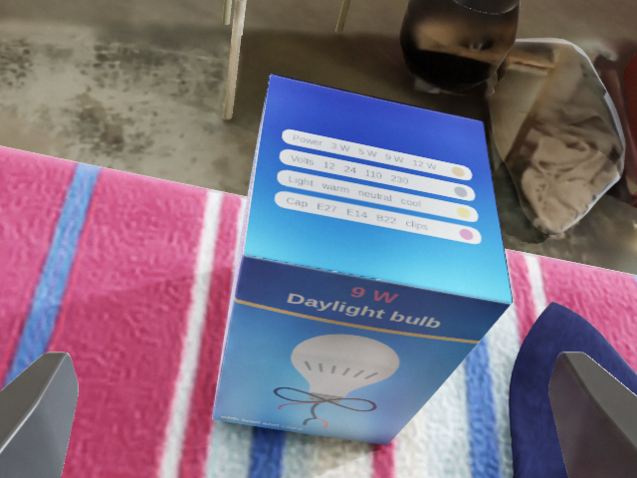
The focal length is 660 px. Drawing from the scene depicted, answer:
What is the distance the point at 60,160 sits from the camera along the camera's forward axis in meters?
0.301

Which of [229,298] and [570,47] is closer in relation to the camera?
[229,298]

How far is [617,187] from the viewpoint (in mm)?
1506

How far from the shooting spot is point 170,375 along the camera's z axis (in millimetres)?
253

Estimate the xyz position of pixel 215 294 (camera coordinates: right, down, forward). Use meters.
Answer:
(-0.044, 0.023, 0.277)

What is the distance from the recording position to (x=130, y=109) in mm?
1363

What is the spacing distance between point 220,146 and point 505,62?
28.37 inches

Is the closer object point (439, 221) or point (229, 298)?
point (439, 221)

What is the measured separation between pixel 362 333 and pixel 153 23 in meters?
1.495

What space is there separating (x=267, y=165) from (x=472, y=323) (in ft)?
0.225

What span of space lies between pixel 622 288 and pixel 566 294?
31 millimetres

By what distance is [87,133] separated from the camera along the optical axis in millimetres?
1304

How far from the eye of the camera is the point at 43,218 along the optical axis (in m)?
0.282

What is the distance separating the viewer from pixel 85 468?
22.9 cm

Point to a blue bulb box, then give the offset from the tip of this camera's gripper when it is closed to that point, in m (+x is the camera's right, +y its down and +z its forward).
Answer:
[374,310], offset (0.016, -0.006, 0.054)

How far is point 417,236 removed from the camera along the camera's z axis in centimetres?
17.3

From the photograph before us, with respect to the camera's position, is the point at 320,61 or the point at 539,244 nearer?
the point at 539,244

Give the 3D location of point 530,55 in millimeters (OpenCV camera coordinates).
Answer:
(498, -433, 1566)
